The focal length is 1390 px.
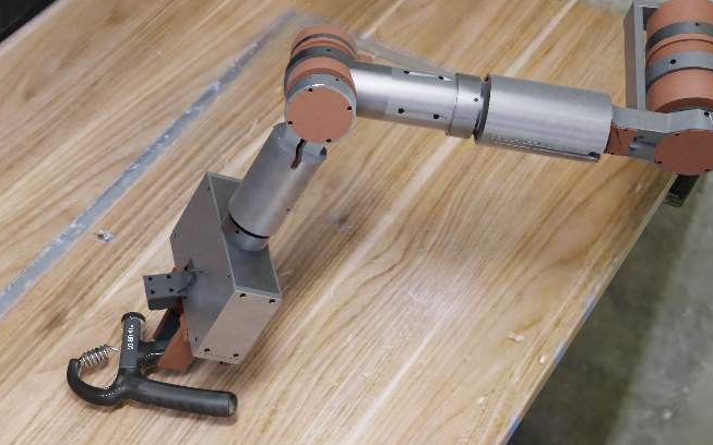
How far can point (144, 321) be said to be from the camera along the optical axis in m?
1.261

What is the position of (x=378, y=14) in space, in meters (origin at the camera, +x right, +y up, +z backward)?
(0.026, 0.249, -1.666)

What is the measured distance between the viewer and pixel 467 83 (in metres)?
1.107

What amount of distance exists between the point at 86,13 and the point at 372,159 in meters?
0.414

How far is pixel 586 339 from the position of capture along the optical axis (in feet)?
6.724

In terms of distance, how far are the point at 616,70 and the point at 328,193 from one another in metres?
0.399

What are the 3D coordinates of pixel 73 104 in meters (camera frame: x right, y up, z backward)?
(-0.311, 0.131, -1.516)

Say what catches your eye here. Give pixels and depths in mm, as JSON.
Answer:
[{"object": "black grip strengthener", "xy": [170, 395], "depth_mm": 1195}]

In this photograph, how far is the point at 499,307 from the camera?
4.386 ft

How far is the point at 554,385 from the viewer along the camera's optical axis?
2143 millimetres

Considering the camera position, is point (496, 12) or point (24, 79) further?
point (496, 12)

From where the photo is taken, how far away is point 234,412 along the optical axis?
47.07 inches

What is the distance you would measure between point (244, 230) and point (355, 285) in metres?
0.236

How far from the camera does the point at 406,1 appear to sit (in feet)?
5.538

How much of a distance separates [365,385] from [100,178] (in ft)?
1.243

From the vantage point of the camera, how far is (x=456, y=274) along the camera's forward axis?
1.365 meters
